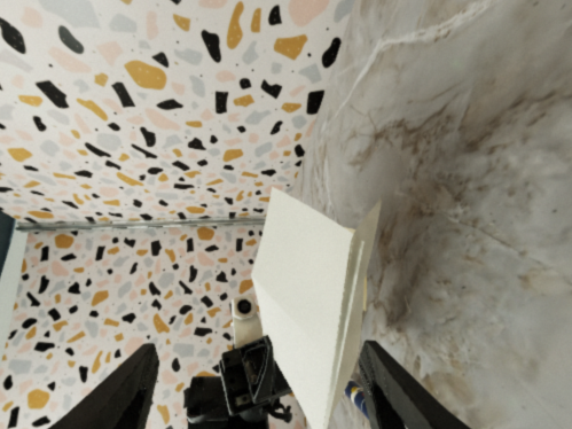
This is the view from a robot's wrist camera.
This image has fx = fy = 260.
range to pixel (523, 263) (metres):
0.153
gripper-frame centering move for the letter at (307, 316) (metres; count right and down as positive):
(0.033, 0.058)
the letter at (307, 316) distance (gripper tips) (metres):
0.098
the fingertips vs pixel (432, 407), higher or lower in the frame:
higher
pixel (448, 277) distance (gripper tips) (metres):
0.186
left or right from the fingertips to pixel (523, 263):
right
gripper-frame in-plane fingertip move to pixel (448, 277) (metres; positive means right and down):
(0.152, 0.045)
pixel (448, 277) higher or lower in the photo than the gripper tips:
higher
